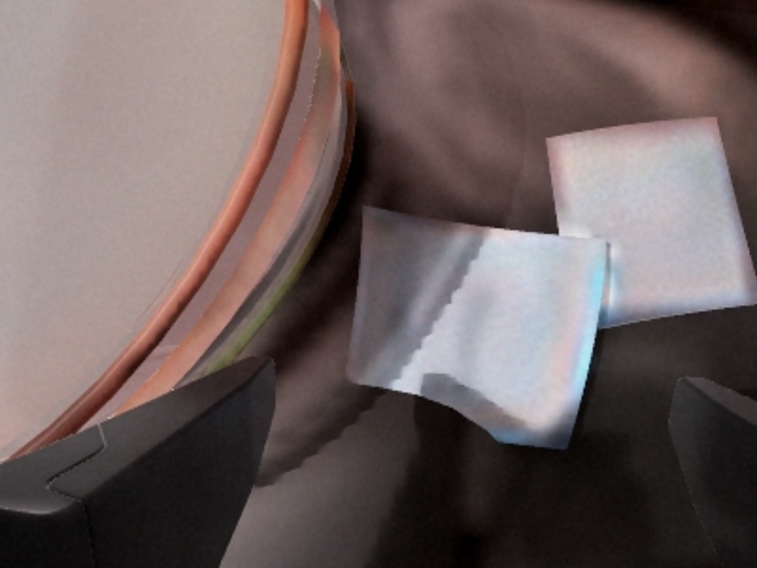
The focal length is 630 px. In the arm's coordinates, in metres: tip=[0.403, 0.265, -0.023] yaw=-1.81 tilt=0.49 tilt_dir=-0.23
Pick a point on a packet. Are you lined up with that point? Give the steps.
Packet: pixel (623, 168)
Going straight down, the gripper lands at: (461, 391)
Offset right in the image ≈ 0.038 m
Offset up in the image ≈ 0.057 m
Image right, in the arm's axes = (cos(yaw), sin(yaw)) = (cos(-1.81), sin(-1.81)) = (-0.237, -0.972)
Image up, in the arm's axes = (-sin(yaw), cos(yaw)) = (0.972, -0.237)
Move = offset right × image right + offset up × image up = 0.038 × (-0.237, -0.972) + 0.057 × (0.972, -0.237) = (0.046, -0.050) m
New position = tip + move = (0.403, 0.265) + (0.046, -0.050) = (0.449, 0.215) m
Distance to move = √(0.046² + (-0.050)²) = 0.068 m
Lined up (within 0.02 m)? 0.068 ≥ 0.02, so no
